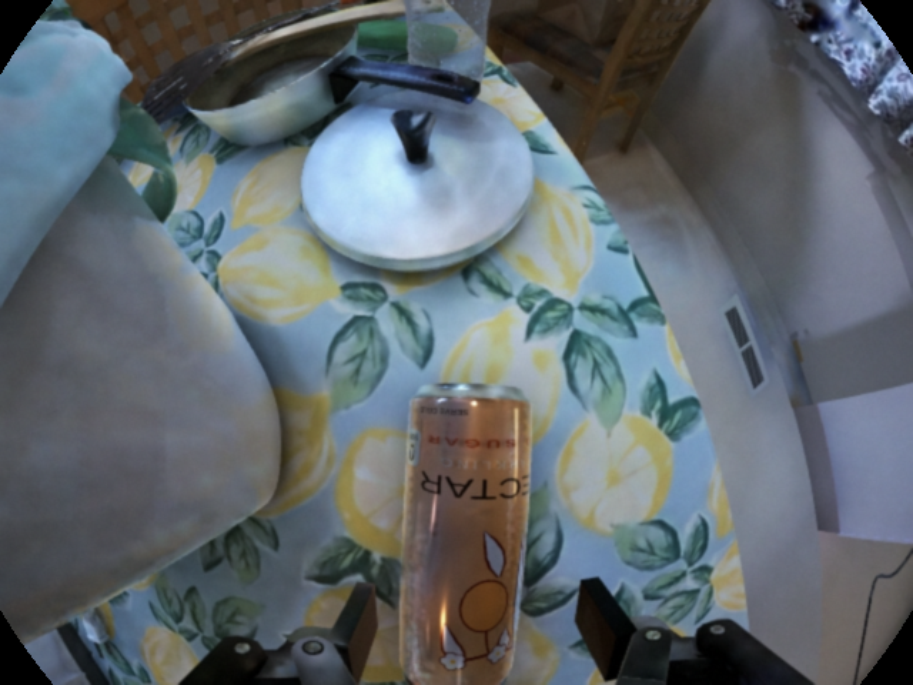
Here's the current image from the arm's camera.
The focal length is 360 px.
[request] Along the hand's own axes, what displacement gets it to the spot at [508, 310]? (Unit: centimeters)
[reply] 2 centimeters right / 13 centimeters up / 8 centimeters forward.
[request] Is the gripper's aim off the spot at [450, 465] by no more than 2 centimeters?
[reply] No.
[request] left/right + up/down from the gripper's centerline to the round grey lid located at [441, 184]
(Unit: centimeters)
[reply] 2 centimeters left / 20 centimeters up.
